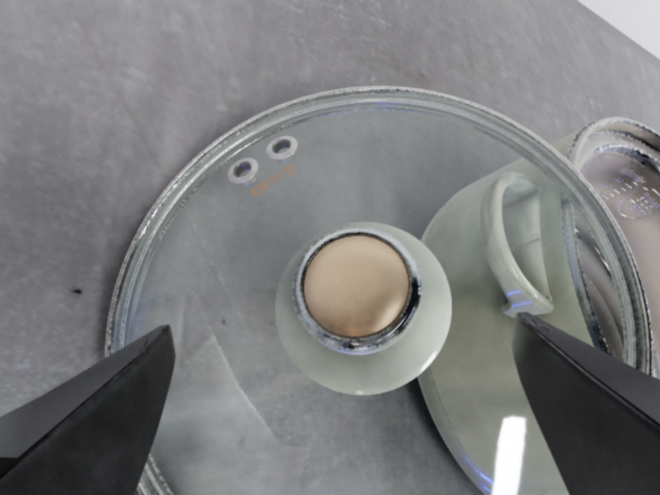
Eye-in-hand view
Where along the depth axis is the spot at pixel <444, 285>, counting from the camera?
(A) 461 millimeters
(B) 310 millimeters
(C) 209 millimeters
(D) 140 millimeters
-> C
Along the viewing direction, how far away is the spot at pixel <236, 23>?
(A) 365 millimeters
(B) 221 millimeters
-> A
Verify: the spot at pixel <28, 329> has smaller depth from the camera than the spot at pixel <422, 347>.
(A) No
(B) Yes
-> A
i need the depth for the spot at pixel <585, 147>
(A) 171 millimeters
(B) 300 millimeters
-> B
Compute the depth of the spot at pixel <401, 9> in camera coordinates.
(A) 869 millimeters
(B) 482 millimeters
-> B
